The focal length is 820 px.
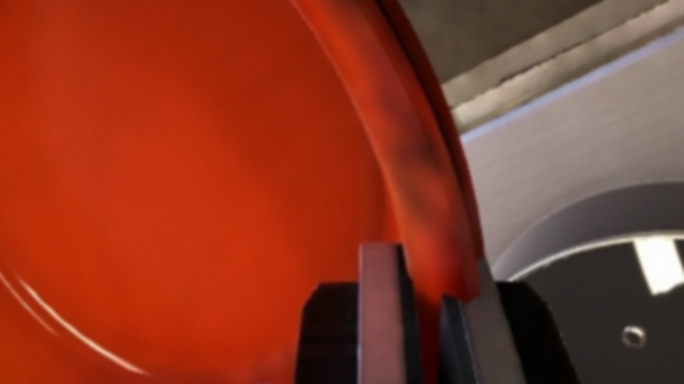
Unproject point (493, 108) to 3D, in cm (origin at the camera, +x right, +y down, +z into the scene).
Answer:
(16.7, -9.2, 89.6)

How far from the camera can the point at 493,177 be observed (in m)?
0.48

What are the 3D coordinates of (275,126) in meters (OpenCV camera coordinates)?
(-0.012, -0.012, 0.156)

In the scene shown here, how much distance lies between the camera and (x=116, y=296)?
0.610 ft

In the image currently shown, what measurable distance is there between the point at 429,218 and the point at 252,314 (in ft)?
0.29

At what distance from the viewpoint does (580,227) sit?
38.2cm

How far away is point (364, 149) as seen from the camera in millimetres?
150

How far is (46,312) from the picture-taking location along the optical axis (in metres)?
0.19

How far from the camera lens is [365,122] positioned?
95 millimetres

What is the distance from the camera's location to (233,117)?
0.519ft

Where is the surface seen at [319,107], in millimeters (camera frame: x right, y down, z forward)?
(-4, -16, 151)

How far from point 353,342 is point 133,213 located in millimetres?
93

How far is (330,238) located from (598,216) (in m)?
0.26

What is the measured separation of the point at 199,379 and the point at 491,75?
44.72 inches

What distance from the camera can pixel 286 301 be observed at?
17.0 cm

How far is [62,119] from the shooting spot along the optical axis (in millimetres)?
173

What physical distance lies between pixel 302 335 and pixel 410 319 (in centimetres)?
1.3
